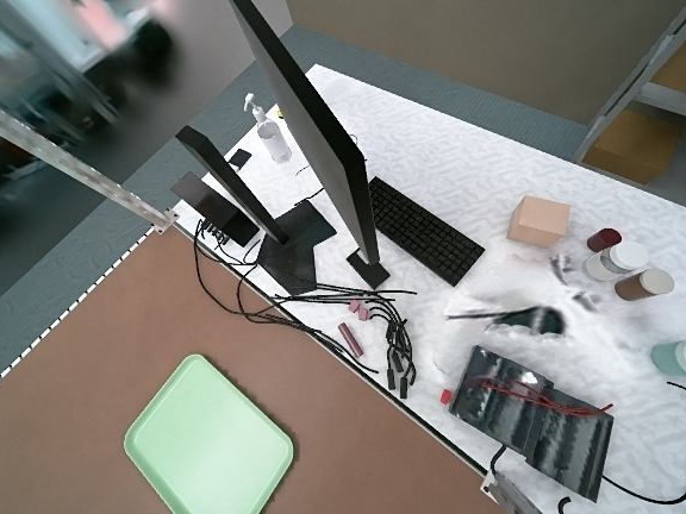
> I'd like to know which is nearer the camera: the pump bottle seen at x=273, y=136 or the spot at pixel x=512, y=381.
The spot at pixel x=512, y=381
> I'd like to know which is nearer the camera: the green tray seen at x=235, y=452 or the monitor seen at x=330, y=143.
The monitor
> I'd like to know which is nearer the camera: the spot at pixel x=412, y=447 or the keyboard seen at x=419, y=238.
The spot at pixel x=412, y=447
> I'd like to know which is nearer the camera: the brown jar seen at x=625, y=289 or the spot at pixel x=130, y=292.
The brown jar seen at x=625, y=289
